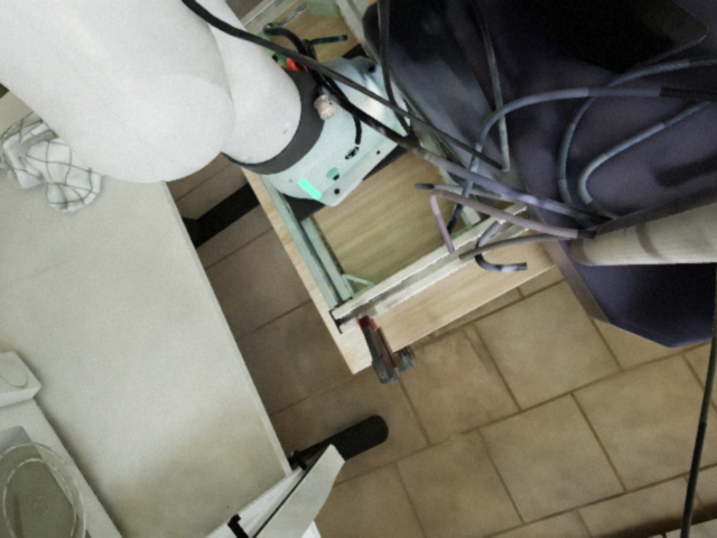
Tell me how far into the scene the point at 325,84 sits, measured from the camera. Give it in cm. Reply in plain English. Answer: The camera is separated from the point at 325,84 by 42 cm.
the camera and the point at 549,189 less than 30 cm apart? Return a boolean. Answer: False
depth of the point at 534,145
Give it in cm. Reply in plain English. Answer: The depth of the point at 534,145 is 44 cm.
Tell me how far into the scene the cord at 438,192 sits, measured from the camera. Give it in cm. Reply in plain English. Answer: The camera sees the cord at 438,192 at a depth of 40 cm.
